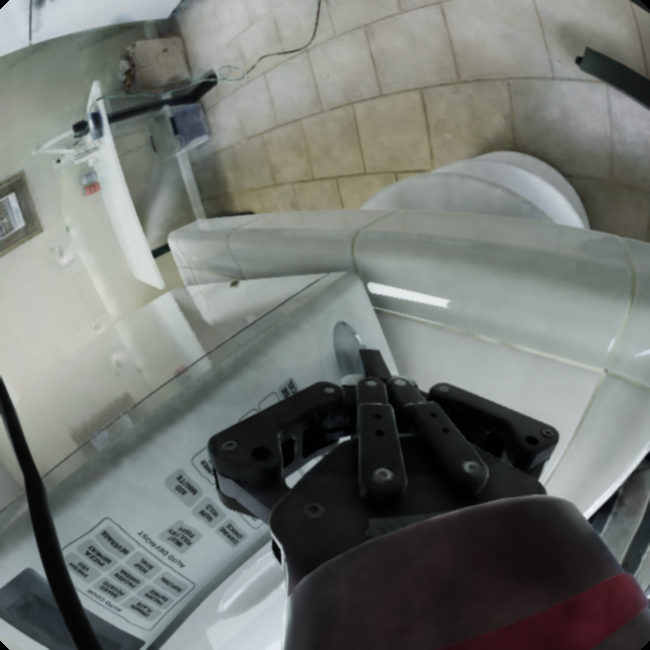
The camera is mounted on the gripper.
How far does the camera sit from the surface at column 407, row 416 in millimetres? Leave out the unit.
104

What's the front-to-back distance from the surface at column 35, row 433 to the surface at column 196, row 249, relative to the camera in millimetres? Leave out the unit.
220

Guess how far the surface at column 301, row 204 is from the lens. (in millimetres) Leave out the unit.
1518

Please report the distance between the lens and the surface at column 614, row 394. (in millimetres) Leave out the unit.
110

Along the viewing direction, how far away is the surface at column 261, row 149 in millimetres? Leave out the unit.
1479

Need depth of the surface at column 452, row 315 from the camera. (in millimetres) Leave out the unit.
167

